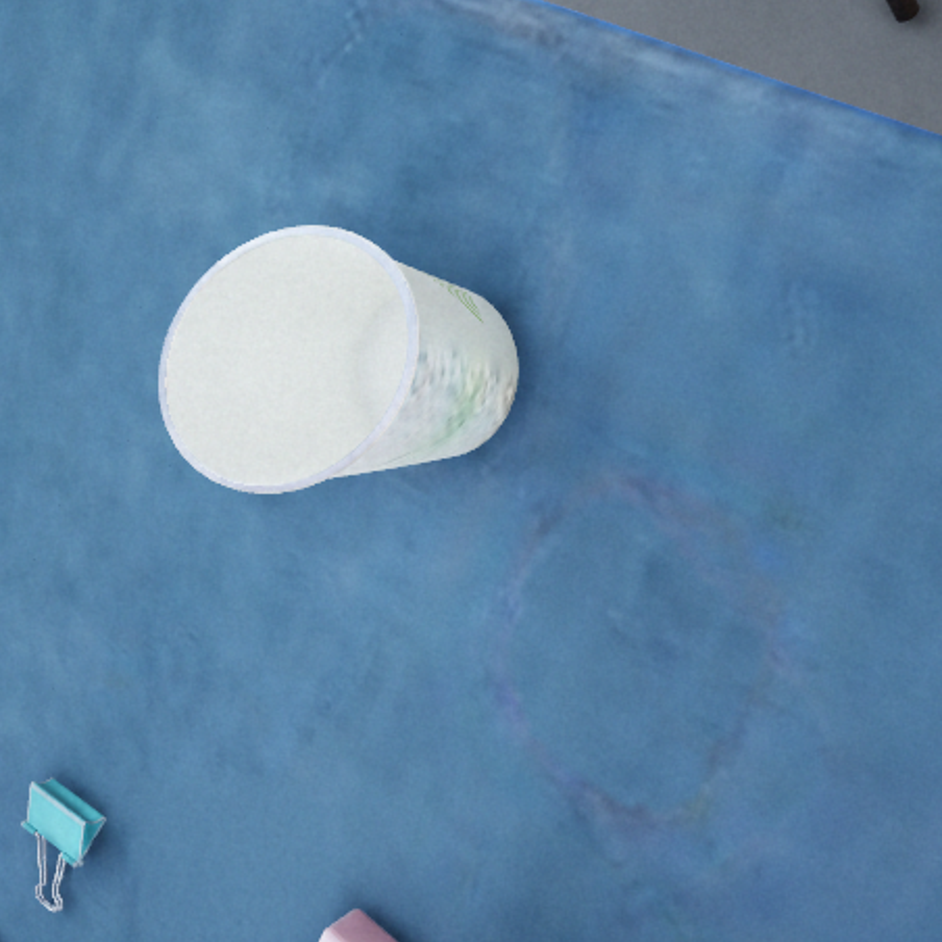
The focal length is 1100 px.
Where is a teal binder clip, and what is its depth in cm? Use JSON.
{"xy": [51, 795], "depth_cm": 42.4}
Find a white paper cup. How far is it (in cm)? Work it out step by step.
Pixel: (319, 376)
Endpoints: (158, 387), (499, 314)
Size in pixels = √((499 − 158)² + (387 − 314)²) = 349 px
Actual size ≈ 9.7 cm
Distance = focal length × actual size / size in pixels = 1100 × 9.7 / 349 = 30.6 cm
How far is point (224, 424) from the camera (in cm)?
30.2
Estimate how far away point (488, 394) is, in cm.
30.6
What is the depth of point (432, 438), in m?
0.291
